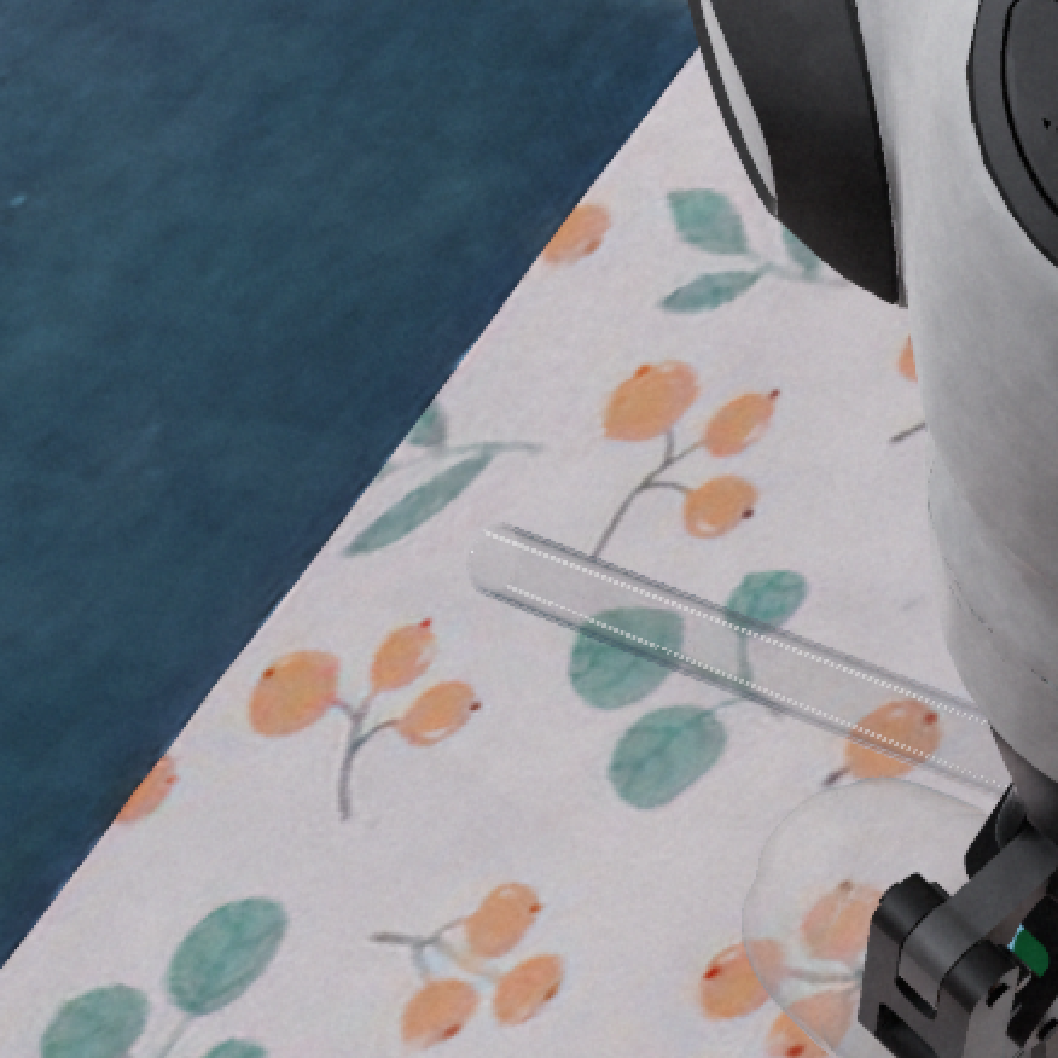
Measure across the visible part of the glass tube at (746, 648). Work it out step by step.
Physical span ≈ 1.9 cm
Endpoints: (729, 693), (758, 620)
Apparent span = sqrt((758 - 729)^2 + (693 - 620)^2) = 79 px
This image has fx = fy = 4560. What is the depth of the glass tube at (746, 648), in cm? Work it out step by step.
Distance = focal length * physical span / apparent span = 4560 * 1.9 / 79 = 109.7 cm
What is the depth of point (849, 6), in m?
0.62
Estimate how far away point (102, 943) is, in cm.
117.6
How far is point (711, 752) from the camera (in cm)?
113.3
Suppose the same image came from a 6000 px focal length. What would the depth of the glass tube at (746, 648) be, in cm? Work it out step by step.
Distance = focal length * physical span / apparent span = 6000 * 1.9 / 79 = 144.3 cm
